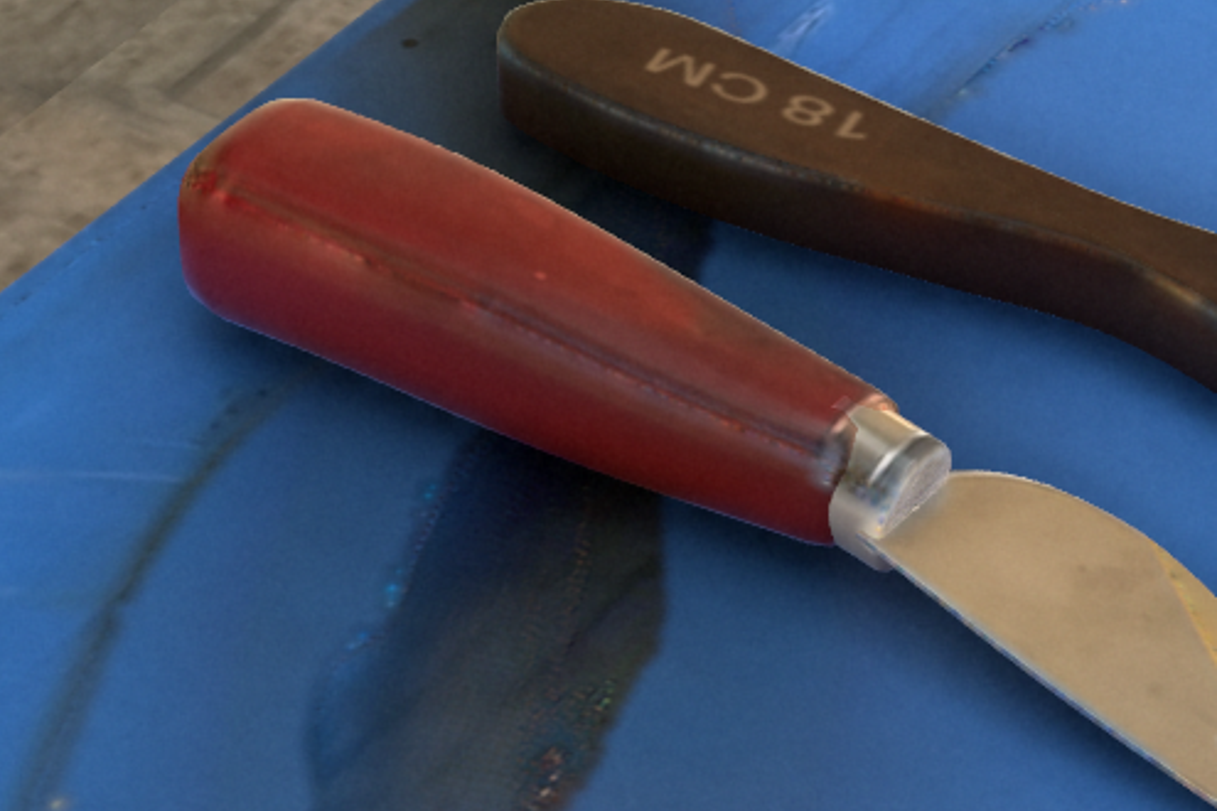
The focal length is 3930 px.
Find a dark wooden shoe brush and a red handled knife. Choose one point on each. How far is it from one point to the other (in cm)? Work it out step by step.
Dark wooden shoe brush: at (837, 175), depth ≈ 54.2 cm
Red handled knife: at (512, 283), depth ≈ 50.8 cm
Gap across the image ≈ 4.8 cm
Depth gap = 54.2 − 50.8 = 3.4 cm
Distance = √(gap across the image² + depth gap²) = √(4.8² + 3.4²) = 5.9 cm
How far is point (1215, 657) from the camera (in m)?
0.48
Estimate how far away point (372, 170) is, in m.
0.52
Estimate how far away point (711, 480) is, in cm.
49.7
